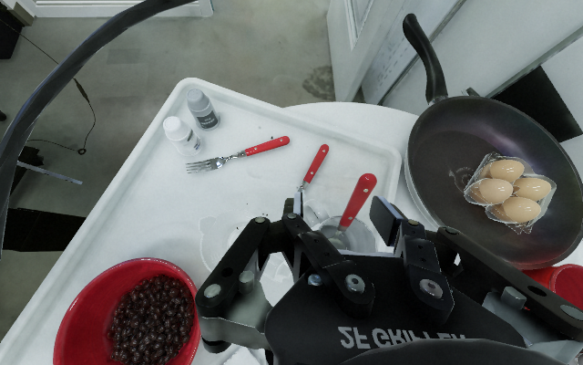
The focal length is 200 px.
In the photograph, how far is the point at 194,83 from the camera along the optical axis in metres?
0.389

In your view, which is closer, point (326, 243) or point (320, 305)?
point (320, 305)

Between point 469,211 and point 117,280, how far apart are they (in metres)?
0.581

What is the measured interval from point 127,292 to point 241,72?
4.540ft

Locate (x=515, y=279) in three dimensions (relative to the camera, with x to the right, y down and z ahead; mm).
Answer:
(92, 40, 82)

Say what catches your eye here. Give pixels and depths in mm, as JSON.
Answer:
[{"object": "grey pepper shaker", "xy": [209, 119], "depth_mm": 360}, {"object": "clear plastic egg carton", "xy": [525, 202], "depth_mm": 310}, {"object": "knife", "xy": [319, 157], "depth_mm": 373}, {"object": "red handled fork", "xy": [284, 140], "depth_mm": 378}, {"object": "red handled spoon", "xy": [363, 185], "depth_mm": 202}, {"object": "red bowl", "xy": [86, 313], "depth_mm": 254}]

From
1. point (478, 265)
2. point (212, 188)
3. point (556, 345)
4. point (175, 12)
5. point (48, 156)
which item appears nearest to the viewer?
point (556, 345)

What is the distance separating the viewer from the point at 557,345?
0.067 m

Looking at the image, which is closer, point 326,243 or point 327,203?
point 326,243

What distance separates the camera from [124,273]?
0.883ft

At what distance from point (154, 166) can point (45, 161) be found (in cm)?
128.5

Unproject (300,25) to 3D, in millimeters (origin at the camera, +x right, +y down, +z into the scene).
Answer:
(65, -1188, 1520)

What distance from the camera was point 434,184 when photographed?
1.264 ft

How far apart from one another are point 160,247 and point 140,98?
1.311m

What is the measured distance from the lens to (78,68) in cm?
7.4

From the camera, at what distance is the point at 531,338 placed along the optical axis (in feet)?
0.219

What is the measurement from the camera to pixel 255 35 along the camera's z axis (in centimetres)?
145.5

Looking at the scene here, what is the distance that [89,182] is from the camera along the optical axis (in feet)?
3.447
